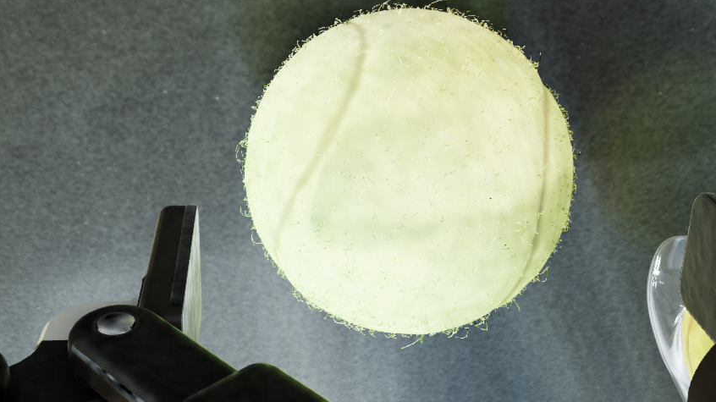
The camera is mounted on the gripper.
How far forward until the jaws are level with the spot at (60,87) (inches)?

2.2 inches

I need to know whether the spot at (137,292) is less than 8 inches from the hand's fingertips. (yes/no)

yes

Figure out whether the spot at (60,87) lies left or right of the hand.

left

